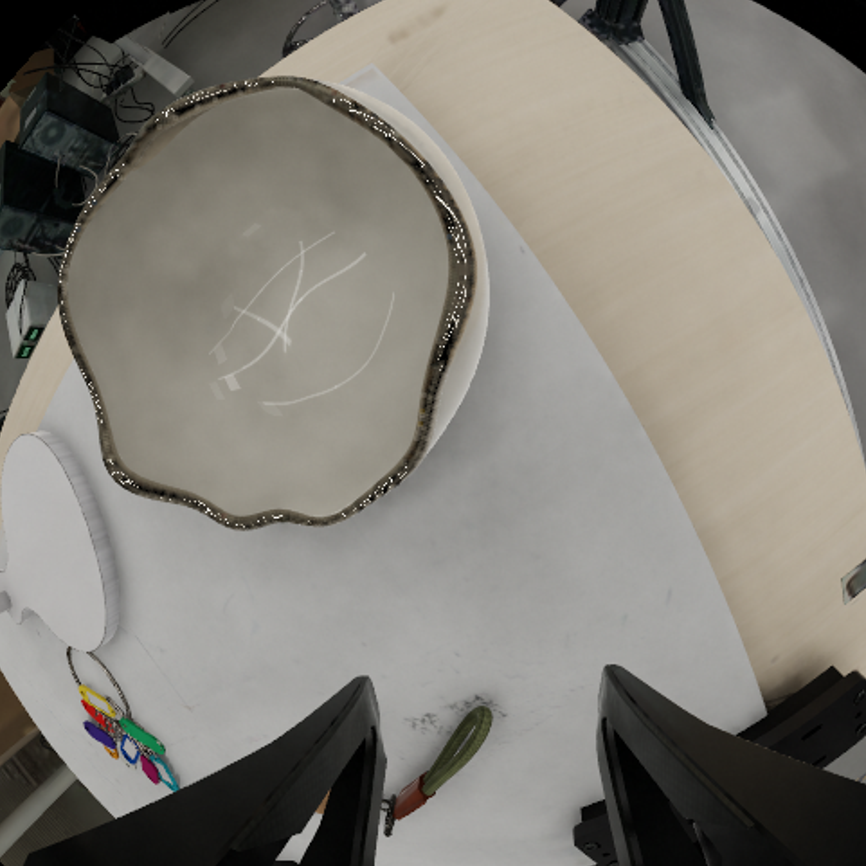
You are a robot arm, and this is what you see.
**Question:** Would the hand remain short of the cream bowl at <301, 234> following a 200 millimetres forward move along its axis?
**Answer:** No.

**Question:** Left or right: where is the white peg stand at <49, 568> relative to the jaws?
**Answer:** Left, as far as I can tell.

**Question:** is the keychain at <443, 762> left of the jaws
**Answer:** Yes.

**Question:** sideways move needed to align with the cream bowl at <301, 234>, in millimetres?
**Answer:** Probably 71 millimetres to the left.

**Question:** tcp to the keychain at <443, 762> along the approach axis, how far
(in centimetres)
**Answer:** Something like 6.9 centimetres.

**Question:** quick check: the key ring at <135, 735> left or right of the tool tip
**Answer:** I'd say left.

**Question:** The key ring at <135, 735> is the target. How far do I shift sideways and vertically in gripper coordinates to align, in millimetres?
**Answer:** To line the gripper up with the key ring at <135, 735> in its own frame, it should move 292 millimetres to the left and 198 millimetres down.

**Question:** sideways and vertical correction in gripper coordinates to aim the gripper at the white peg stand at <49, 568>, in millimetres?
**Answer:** It's 310 millimetres to the left and 42 millimetres down in the gripper's frame.

